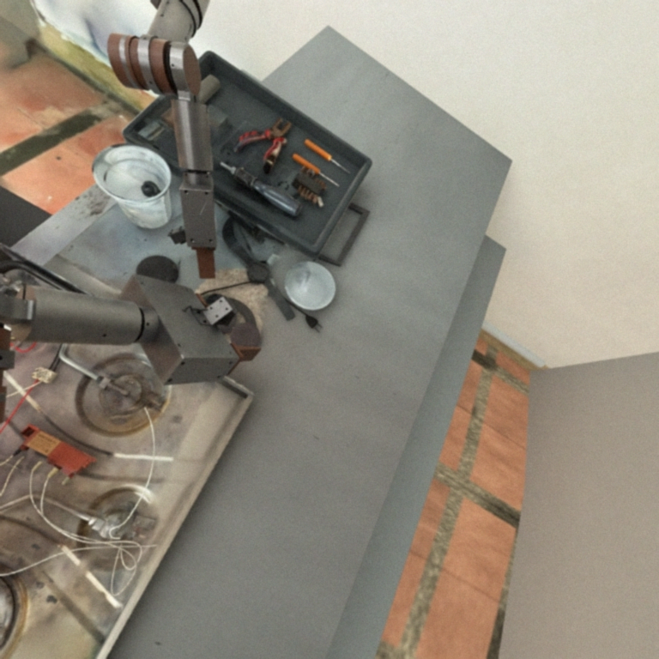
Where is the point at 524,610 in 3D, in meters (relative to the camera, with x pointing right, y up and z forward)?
(0.936, -1.347, 1.394)

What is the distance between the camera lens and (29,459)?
42.5 centimetres

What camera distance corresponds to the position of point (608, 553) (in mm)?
1237

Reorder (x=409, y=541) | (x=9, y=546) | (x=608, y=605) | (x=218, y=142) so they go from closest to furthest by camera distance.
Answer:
1. (x=9, y=546)
2. (x=218, y=142)
3. (x=409, y=541)
4. (x=608, y=605)

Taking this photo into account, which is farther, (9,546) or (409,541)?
(409,541)

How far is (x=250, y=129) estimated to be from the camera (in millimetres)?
656

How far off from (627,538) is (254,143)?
6.521ft

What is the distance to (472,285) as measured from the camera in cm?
122.7

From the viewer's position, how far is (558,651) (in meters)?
1.221

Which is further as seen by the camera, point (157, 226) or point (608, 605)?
point (608, 605)

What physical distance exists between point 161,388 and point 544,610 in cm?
192.3

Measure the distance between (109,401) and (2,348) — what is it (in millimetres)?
288

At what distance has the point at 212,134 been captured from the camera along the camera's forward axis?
60.8 cm

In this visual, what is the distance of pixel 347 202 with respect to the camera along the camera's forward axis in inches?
25.73

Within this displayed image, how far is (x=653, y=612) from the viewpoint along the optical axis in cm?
105.4

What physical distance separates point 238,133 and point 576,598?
212.6 cm

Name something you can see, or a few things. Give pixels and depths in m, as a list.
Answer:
- plastic cup (138, 173): 0.559 m
- screwdriver (292, 204): 0.603 m
- black wristwatch (259, 269): 0.625 m
- red ignition module (62, 452): 0.420 m

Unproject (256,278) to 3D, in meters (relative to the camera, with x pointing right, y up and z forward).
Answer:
(-0.154, 0.108, 0.617)
